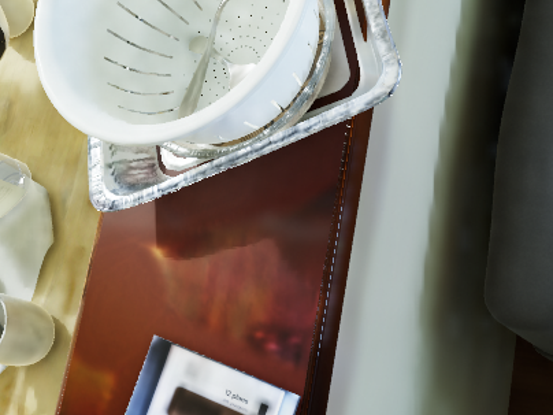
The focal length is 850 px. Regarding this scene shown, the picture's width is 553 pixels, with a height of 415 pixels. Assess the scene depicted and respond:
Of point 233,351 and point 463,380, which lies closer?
point 233,351

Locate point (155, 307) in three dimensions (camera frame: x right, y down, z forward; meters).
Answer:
(-0.116, 0.096, 0.814)

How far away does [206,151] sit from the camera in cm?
77.7

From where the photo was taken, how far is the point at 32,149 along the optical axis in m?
1.16

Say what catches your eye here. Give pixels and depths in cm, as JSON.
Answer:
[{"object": "white mug", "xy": [14, 344], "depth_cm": 98.4}, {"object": "booklet", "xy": [177, 404], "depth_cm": 77.2}, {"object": "aluminium foil tray", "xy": [123, 189], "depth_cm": 81.3}, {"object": "fork", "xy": [192, 99], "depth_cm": 78.8}]

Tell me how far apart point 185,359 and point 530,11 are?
72.0cm

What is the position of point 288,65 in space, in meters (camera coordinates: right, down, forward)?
(0.009, -0.115, 0.687)

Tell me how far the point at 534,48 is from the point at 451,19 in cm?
12.6

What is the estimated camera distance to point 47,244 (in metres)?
1.09

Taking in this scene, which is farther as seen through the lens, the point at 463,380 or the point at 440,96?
the point at 463,380

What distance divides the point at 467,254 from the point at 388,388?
36.4cm

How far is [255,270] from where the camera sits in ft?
2.55

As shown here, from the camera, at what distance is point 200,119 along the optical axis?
2.105 feet

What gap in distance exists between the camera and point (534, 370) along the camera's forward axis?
1.69m

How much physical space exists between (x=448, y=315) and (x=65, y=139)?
2.029ft

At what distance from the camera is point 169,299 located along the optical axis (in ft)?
2.66

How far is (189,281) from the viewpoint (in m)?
0.81

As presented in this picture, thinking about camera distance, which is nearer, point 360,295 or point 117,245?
point 117,245
